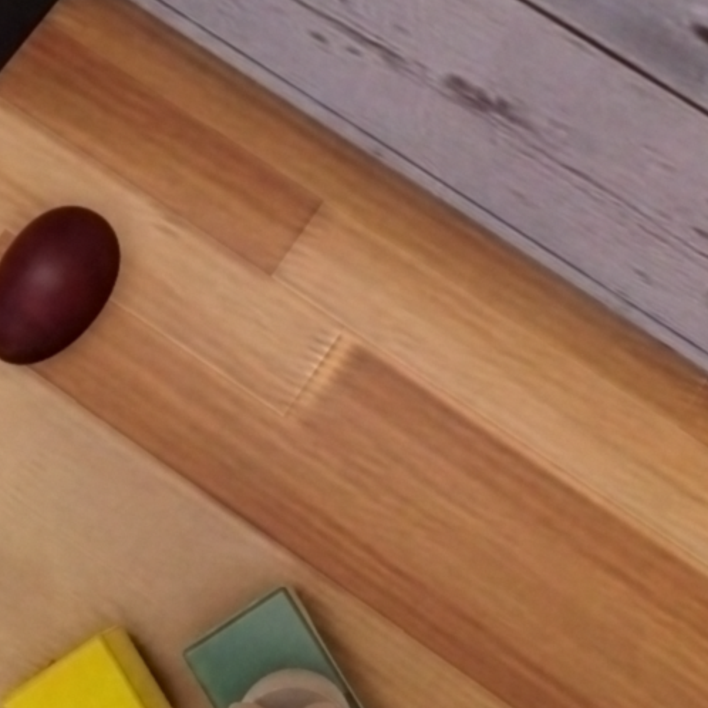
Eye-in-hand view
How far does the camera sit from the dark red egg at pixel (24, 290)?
28.9cm
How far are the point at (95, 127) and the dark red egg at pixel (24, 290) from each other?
5.7cm
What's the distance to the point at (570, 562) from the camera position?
29.7cm
